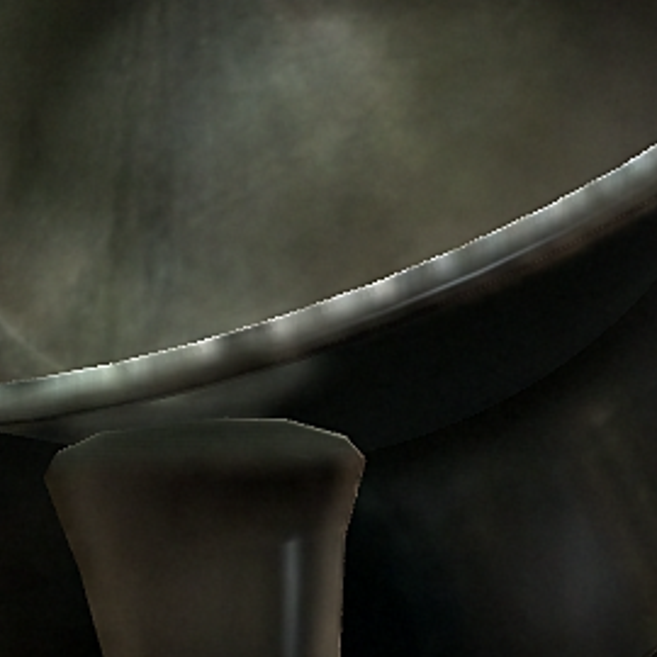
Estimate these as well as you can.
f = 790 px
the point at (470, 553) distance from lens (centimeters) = 12.3
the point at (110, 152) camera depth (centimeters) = 15.4
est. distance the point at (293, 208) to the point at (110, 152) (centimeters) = 4.1
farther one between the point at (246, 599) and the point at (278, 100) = point at (278, 100)
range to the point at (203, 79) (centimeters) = 15.5
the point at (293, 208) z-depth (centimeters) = 14.3
